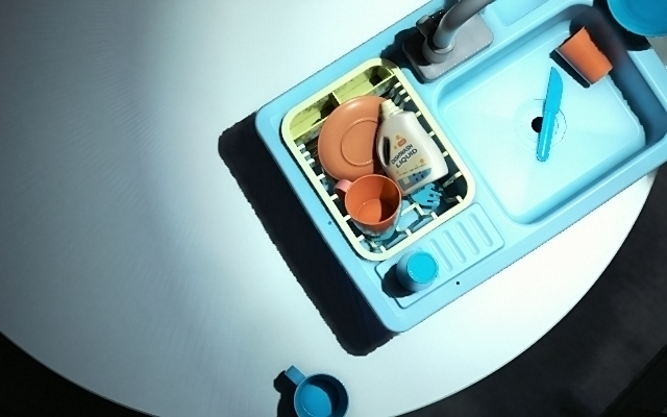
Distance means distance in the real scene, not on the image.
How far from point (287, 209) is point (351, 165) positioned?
0.353ft

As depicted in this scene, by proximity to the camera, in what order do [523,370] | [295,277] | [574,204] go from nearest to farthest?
[574,204] → [295,277] → [523,370]

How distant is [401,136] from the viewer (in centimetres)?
116.1

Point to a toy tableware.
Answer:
(368,201)

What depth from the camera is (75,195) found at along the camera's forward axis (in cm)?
125.4

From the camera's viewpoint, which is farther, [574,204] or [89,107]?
[89,107]

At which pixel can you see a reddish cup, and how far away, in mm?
(578, 52), 1219 mm

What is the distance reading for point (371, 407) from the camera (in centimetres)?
124.8

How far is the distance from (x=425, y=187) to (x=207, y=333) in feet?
0.926

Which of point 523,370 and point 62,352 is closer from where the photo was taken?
point 62,352

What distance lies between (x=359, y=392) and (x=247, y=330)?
0.138m

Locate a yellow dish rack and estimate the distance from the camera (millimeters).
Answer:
(370, 74), 1207 millimeters

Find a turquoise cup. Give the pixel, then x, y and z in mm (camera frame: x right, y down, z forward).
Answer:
[418, 269], at (81, 58, 1108)

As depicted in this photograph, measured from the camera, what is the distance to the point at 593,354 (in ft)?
7.623

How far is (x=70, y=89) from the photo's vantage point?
1.265 m

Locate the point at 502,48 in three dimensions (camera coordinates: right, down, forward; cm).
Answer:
(17.5, -16.6, 119.5)

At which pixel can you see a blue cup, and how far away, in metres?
(319, 393), 1.243 metres

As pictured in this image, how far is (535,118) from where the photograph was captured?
125.0cm

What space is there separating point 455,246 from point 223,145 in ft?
0.939

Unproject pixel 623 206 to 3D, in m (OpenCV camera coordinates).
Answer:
(0.322, -0.002, 1.282)

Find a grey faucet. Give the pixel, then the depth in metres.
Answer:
[445, 42], 1.102 metres

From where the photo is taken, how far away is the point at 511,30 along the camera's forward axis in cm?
119.4

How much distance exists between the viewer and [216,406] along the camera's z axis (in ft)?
4.067
